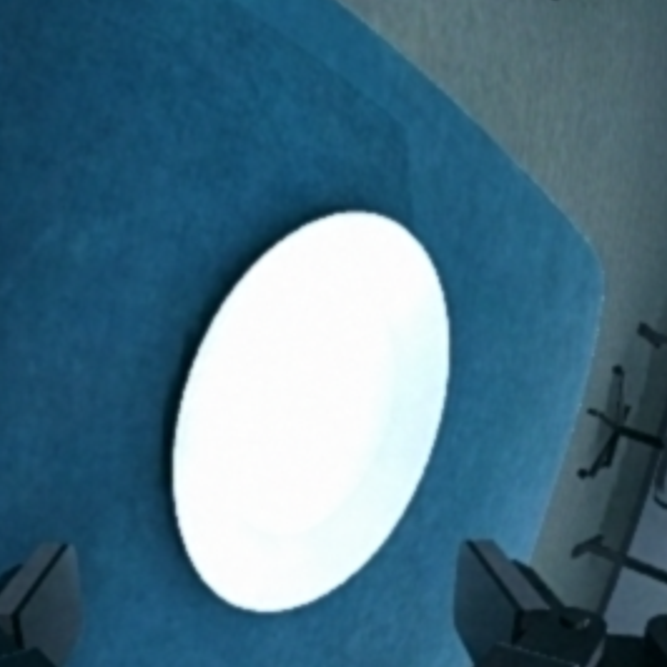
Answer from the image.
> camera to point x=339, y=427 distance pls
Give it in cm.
35.7cm
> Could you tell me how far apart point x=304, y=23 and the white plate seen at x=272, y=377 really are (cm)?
16.2cm
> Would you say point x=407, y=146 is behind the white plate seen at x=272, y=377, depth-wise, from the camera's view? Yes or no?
Yes
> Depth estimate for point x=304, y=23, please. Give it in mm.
279mm
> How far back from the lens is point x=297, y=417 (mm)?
328mm
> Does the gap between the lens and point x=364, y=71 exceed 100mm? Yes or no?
Yes
